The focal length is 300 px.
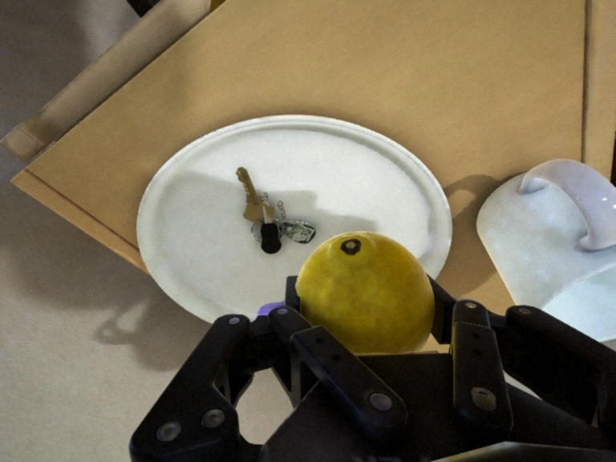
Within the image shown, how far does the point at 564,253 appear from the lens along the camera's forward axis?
16.8cm

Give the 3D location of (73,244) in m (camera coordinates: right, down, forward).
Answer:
(-0.267, 0.015, 0.340)

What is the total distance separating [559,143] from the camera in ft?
0.707

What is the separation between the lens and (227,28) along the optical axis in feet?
0.541

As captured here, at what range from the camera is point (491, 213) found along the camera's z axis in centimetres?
22.6

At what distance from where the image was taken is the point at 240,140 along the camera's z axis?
20.1 cm

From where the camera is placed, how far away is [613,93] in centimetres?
19.0

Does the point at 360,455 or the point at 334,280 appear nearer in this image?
the point at 360,455

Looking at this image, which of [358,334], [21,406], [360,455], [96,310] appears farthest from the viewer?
[96,310]

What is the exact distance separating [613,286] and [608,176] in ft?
0.283

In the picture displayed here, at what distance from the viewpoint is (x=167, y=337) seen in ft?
1.304

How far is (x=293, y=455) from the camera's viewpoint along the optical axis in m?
0.065

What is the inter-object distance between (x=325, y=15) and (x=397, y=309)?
156 millimetres

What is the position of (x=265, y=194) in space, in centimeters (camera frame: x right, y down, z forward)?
(-3.3, -2.8, 22.7)

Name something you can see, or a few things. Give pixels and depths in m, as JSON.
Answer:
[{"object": "keys", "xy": [261, 209], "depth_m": 0.235}]

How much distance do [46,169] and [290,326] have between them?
0.757ft

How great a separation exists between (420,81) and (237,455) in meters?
0.205
